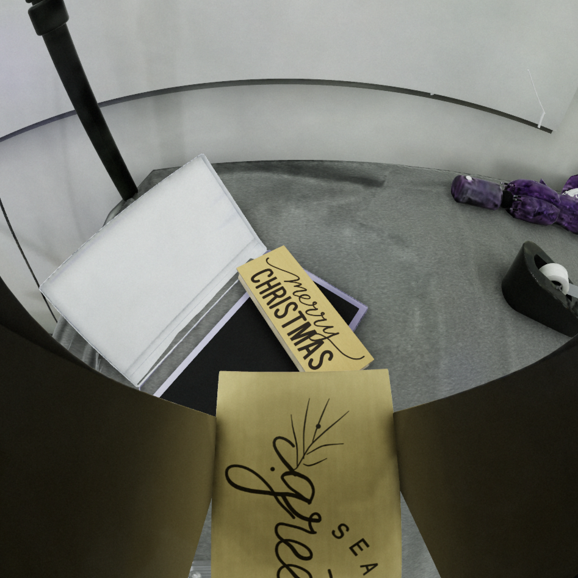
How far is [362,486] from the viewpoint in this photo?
6.7cm

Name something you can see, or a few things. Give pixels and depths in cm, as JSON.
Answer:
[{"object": "gold rectangular block", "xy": [274, 278], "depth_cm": 26.8}, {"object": "black tape dispenser", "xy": [527, 280], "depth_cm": 25.4}, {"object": "white tape roll", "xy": [556, 271], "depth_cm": 24.5}]

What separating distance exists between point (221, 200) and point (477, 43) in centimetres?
37.6

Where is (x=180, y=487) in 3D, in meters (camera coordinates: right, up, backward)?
(-0.020, -0.038, -0.046)

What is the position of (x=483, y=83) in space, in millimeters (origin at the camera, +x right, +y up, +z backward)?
(266, 274, -286)

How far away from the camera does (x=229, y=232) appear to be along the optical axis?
297mm

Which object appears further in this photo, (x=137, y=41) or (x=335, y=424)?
(x=137, y=41)

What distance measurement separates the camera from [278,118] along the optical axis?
1.152 ft

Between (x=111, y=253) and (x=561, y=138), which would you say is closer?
(x=111, y=253)

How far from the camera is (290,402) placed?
0.263 ft

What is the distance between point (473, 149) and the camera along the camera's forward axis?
15.22 inches

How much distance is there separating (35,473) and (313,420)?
71mm

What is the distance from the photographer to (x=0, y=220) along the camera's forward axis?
0.419m

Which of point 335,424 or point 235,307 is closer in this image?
point 335,424

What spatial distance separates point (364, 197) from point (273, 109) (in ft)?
0.533

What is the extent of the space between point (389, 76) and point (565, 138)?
0.376 meters

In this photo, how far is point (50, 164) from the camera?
35.0cm

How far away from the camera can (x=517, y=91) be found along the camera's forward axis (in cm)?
28.3
